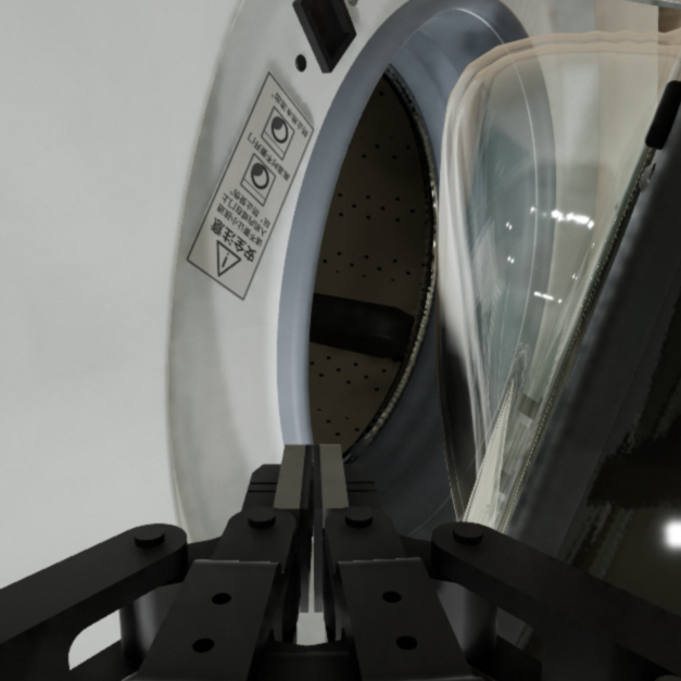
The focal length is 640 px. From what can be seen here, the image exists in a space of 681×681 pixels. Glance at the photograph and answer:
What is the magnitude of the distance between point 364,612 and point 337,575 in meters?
0.013

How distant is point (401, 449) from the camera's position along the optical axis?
51.7 centimetres

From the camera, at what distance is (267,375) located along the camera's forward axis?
0.267 metres

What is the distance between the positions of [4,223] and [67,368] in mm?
39

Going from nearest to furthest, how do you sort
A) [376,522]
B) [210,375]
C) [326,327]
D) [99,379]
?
[376,522]
[99,379]
[210,375]
[326,327]

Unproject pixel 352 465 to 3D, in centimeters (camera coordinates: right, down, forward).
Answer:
(0.3, 2.9, 15.0)

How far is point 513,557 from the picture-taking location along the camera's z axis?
0.101m

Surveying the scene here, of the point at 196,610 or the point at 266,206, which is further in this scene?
the point at 266,206

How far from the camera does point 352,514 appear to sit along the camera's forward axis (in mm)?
112

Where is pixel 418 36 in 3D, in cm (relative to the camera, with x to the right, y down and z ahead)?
(4.9, -19.1, 40.5)

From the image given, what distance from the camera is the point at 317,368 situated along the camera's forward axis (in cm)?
71.8

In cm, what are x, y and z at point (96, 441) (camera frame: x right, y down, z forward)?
(-6.7, 2.8, 17.4)

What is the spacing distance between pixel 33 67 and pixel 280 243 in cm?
12.5

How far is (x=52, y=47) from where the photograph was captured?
5.70 inches

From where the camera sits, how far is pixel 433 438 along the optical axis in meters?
0.520

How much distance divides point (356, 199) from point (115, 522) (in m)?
0.561

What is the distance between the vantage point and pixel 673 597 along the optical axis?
5.57 inches

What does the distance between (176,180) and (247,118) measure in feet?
0.196

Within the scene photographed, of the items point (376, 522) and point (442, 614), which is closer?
point (442, 614)

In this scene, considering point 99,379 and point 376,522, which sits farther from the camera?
point 99,379

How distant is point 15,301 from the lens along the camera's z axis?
0.486 ft

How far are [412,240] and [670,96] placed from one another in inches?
19.83

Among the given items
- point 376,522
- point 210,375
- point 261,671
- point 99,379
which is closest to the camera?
point 261,671
